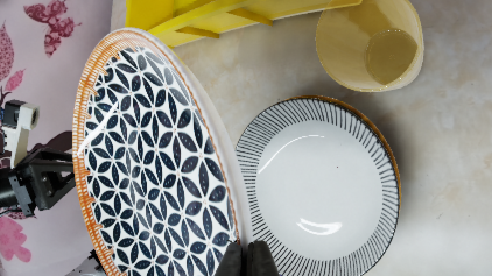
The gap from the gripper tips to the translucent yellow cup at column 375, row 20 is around 24 cm.
